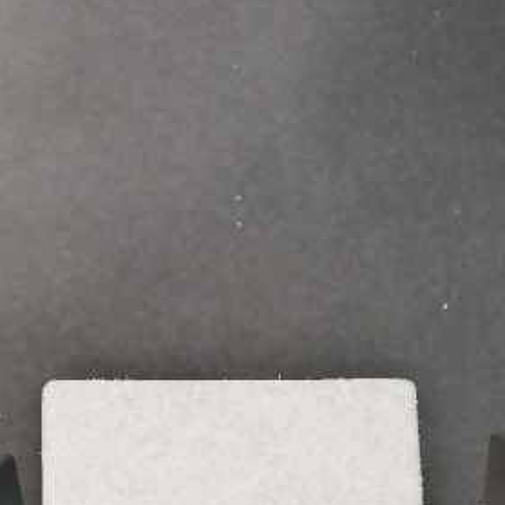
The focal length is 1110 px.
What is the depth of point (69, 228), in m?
0.337
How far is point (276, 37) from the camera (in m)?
0.360
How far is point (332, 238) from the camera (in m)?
0.352
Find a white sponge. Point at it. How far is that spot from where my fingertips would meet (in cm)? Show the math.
Where the fingertips would meet: pixel (251, 454), depth ≈ 15.7 cm
White sponge: pixel (288, 444), depth ≈ 30.6 cm
Ahead = object depth - fingertip depth = 30.6 - 15.7 = 14.9 cm
Right of the fingertips ≈ 1.5 cm
Down from the fingertips ≈ 0.5 cm
Distance = sqrt(ahead^2 + right^2 + down^2) = sqrt(14.9^2 + 1.5^2 + 0.5^2) = 15.0 cm
